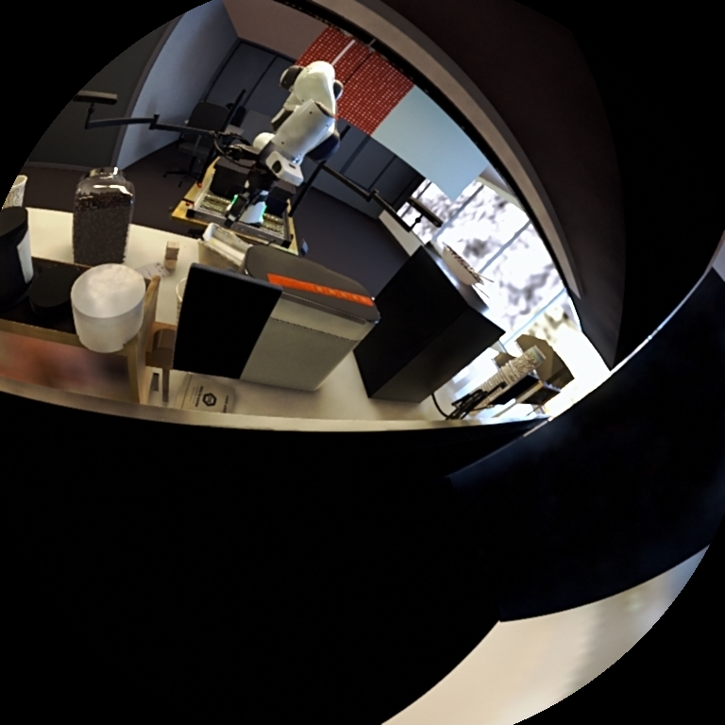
Is the distance from the camera to the black appliance at (416, 336) smaller than the distance from the camera to the orange strip at (281, 279)? True or false? false
Find the depth of the bowl at (455, 261). I need it in inches. ~22.4 inches
how about the point at (90, 485), is it farther than 8.3 inches from the camera
True or false? true
From where the camera stands, is the short white cylinder at (108, 297) or the steel bin at (332, 327) closer? the short white cylinder
What depth would a depth sensor at the camera report for the jar at (111, 199) in inches? ~11.0 inches
Camera-to-point at (389, 573) range in inches? ~47.0 inches
